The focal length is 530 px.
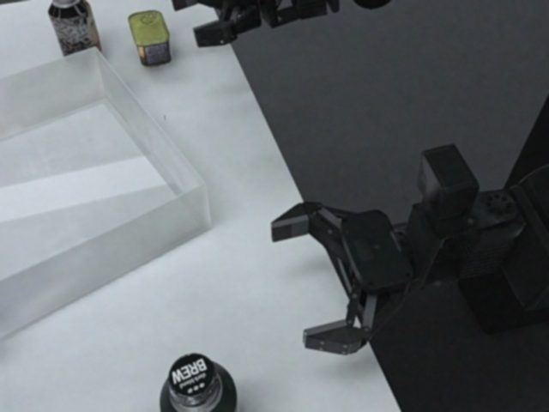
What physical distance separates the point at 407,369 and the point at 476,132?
114.0 cm

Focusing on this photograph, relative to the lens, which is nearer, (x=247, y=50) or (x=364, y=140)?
(x=364, y=140)

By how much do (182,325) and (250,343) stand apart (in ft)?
0.260

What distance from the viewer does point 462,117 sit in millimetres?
2032

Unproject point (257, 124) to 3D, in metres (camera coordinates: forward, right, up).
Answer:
(0.801, -0.025, 0.122)

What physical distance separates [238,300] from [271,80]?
1.682 meters

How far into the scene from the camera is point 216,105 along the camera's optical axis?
2.726 feet

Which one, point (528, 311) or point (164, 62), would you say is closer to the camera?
point (164, 62)

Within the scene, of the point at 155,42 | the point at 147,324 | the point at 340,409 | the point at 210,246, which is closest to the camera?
the point at 340,409

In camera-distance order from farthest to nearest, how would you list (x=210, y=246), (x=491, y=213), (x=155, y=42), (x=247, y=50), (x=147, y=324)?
(x=247, y=50), (x=155, y=42), (x=210, y=246), (x=147, y=324), (x=491, y=213)

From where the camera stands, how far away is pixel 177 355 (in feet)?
1.848

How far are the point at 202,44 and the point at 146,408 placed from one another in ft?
1.526

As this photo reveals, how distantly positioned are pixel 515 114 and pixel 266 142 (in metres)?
1.597

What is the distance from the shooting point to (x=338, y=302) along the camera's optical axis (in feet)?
1.982

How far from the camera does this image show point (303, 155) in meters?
1.886

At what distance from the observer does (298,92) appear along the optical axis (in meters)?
2.120

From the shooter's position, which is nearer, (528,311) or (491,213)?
(491,213)

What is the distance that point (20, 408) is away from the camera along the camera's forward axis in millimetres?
528

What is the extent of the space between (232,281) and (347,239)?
187 millimetres

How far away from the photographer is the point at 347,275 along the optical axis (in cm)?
51.2

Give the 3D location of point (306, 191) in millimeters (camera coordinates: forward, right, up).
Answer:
(1774, 107, 47)

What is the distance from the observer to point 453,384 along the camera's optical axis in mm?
1117

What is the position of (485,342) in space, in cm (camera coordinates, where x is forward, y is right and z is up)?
(118.0, 46.7, -30.1)
